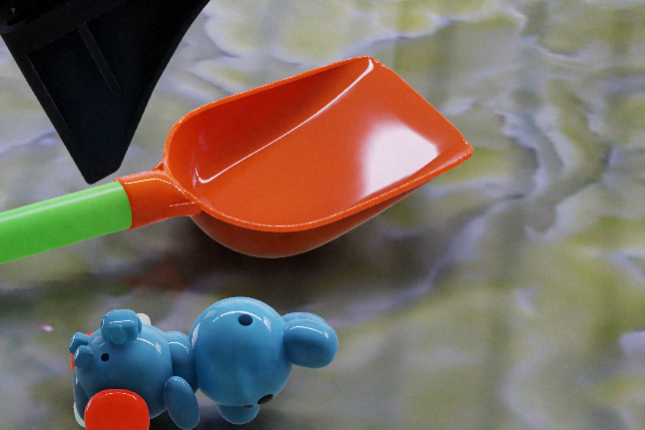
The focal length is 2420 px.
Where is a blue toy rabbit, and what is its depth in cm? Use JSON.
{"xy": [112, 407], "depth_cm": 83.2}
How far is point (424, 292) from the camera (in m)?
0.939
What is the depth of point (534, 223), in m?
0.982
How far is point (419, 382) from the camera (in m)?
0.891
